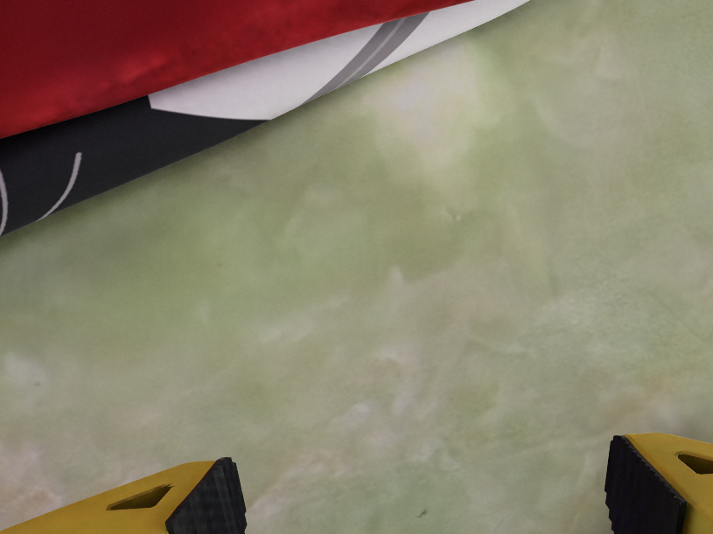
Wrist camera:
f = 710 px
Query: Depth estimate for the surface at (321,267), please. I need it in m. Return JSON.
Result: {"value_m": 0.218}
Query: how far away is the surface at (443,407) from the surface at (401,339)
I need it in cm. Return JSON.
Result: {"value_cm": 2.4}
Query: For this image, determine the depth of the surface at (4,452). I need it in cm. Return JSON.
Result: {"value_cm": 21.7}
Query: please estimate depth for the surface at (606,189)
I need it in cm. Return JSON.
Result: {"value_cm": 21.7}
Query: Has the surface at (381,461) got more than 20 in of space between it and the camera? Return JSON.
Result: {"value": false}
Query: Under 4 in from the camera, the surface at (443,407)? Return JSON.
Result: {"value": false}
